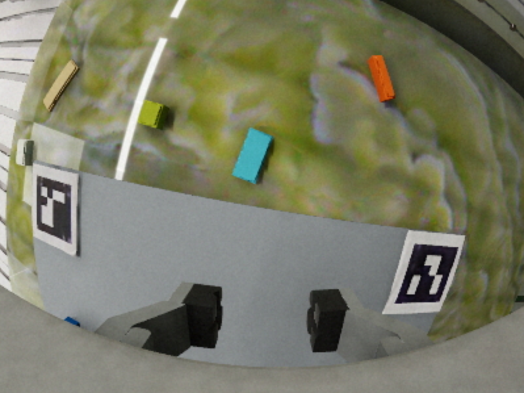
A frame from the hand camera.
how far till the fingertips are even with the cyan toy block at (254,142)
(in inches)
That'd be 2.7 inches.
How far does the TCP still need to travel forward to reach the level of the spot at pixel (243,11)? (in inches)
I'd say 2.9 inches.
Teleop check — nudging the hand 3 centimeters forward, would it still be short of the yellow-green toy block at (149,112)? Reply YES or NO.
YES
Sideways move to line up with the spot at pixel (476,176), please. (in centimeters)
I'd say 17.8 centimeters to the right.
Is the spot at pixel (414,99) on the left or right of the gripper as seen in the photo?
That's right.
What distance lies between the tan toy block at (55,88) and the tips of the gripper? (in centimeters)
22.7 centimeters in a straight line.
